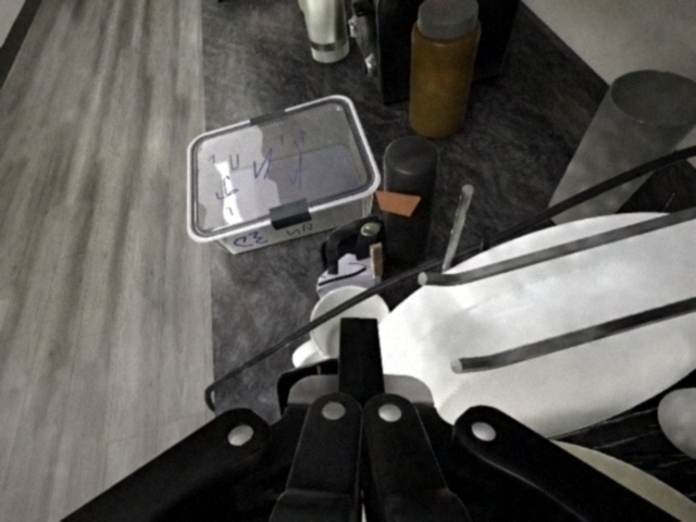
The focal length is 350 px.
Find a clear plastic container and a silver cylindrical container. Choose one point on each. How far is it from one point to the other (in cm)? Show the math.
Clear plastic container: pixel (246, 194), depth ≈ 49.8 cm
Silver cylindrical container: pixel (330, 26), depth ≈ 69.7 cm
Offset in the image plane ≈ 38.2 cm
Depth offset = 69.7 - 49.8 = 19.9 cm
Total distance = √(offset in the image plane² + depth offset²) = √(38.2² + 19.9²) = 43.1 cm
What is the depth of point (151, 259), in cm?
165.5
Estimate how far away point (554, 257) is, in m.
0.107
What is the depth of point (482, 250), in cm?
16.4
